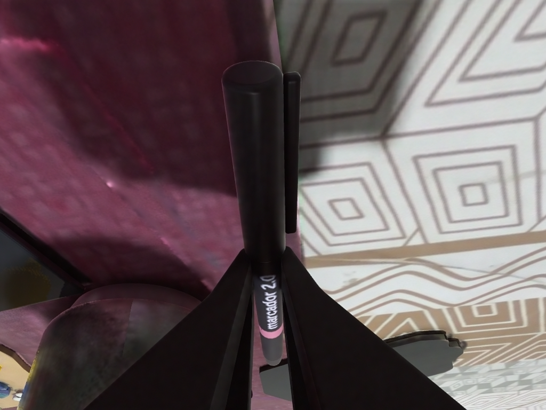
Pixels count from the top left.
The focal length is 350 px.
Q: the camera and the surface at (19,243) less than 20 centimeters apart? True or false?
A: True
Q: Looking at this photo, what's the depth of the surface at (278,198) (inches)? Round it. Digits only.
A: 3
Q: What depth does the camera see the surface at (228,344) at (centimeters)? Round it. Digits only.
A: 6
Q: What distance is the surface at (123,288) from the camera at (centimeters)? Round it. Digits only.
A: 17
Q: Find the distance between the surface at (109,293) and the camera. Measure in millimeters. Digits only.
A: 170
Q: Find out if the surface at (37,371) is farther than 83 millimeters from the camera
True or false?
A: True
